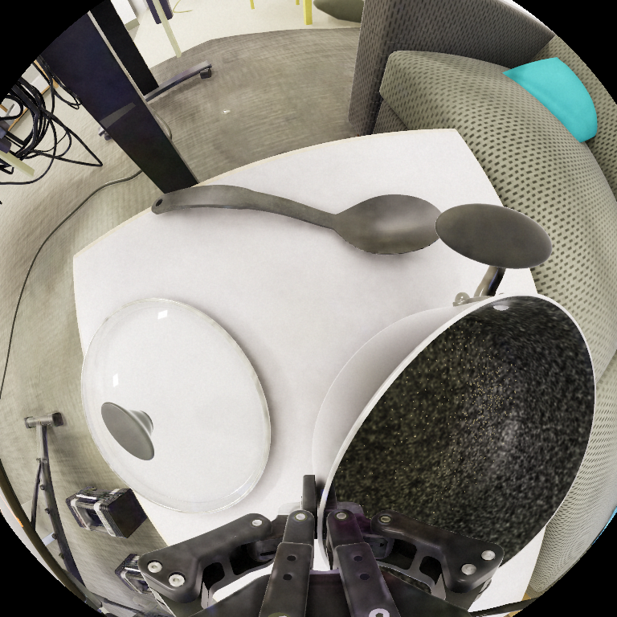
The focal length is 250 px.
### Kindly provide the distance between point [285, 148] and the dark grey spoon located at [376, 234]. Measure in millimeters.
The distance separating point [285, 148] and the dark grey spoon located at [376, 234] is roughly 695 mm.

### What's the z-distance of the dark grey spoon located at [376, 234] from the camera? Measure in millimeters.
Measured from the camera, the dark grey spoon located at [376, 234] is 227 mm away.

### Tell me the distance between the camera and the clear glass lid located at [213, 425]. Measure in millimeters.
The clear glass lid located at [213, 425] appears at a camera distance of 188 mm.

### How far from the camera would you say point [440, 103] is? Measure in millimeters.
The camera's distance to point [440, 103] comes out to 302 mm.

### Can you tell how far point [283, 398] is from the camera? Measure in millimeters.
From the look of it, point [283, 398] is 219 mm from the camera.

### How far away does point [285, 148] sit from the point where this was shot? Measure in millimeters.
From where the picture was taken, point [285, 148] is about 728 mm away.

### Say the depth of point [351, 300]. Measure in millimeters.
Seen from the camera, point [351, 300] lies at a depth of 227 mm.

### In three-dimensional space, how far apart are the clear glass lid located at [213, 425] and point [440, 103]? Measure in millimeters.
The direct distance between the clear glass lid located at [213, 425] and point [440, 103] works out to 566 mm.

